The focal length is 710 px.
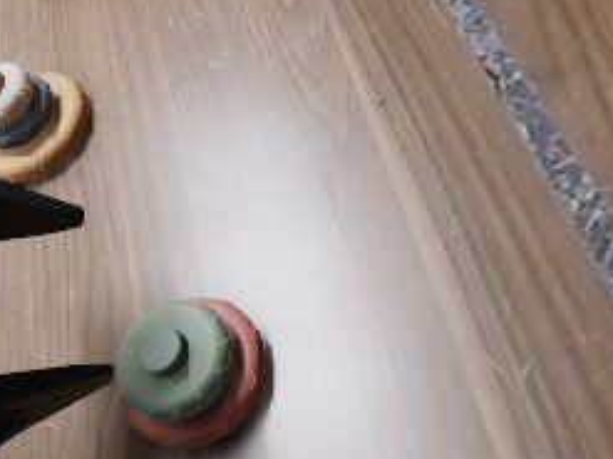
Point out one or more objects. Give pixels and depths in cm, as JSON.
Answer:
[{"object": "large orange disk", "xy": [53, 155], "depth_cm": 50.8}, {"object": "red disk", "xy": [222, 423], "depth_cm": 36.3}, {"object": "green disk", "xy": [170, 380], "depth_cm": 36.1}]

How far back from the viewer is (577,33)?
426 mm

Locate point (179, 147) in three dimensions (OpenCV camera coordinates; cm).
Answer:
(-8.7, -5.5, 48.9)

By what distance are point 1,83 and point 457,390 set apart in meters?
0.37

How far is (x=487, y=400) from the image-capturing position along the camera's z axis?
341 millimetres

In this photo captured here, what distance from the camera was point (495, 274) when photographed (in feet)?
1.22

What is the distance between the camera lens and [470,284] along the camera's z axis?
0.37m

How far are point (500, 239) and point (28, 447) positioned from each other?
0.976ft

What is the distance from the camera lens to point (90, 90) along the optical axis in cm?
54.9

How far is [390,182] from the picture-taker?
0.42 m

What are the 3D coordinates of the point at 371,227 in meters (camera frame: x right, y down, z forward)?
(0.037, -0.001, 0.409)

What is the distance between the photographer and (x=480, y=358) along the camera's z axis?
35.2 cm

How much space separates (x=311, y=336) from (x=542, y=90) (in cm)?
19.3

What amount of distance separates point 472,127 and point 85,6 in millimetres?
360

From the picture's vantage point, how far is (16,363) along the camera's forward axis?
1.462 feet
